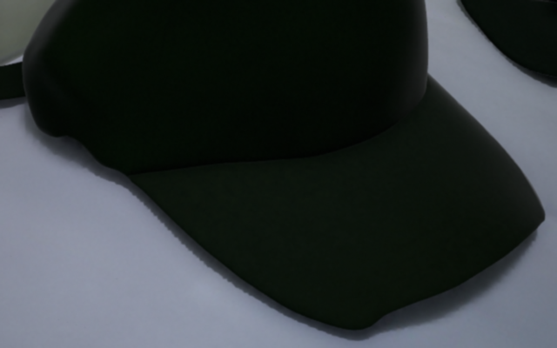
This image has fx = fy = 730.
The range from the camera to the surface at x=144, y=283 is 28.7 centimeters.
A straight line from the surface at x=47, y=254 to the surface at x=222, y=56 would be 10.5 centimeters long.
The distance between the lens and the surface at x=478, y=61 is 46.4 centimeters.
The picture puts the surface at x=47, y=254 at a depth of 29.1 centimeters.
The vector from the surface at x=82, y=232 to the surface at x=386, y=336 has a length of 13.0 centimeters.
From the viewpoint of this photo, the surface at x=222, y=56 is 28.9 centimeters away.
